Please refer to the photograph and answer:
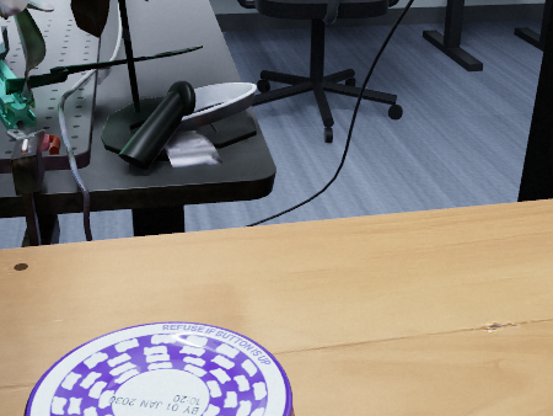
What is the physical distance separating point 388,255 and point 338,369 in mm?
123

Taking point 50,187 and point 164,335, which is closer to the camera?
point 164,335

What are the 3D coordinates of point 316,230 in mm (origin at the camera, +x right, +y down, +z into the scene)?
(27, 15, 561)

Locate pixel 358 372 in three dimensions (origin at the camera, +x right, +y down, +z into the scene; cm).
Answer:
(4.2, 8.4, 42.6)

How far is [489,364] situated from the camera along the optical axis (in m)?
0.432

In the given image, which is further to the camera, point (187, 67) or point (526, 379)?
point (187, 67)

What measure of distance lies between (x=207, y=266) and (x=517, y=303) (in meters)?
0.189

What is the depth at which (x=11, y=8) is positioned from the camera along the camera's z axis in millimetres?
637

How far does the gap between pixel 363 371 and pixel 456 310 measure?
0.081 metres

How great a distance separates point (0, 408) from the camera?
1.320ft

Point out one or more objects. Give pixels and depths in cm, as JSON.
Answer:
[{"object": "black handle", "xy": [166, 122], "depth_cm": 68.8}]

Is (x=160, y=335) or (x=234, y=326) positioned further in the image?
(x=234, y=326)

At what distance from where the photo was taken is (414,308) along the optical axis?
1.569 feet

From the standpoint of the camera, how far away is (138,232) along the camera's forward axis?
114.4cm

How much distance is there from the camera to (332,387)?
0.416 meters

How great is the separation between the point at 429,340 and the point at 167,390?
26.4cm

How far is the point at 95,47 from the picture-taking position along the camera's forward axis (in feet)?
3.141

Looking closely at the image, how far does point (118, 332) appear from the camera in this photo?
0.764 ft
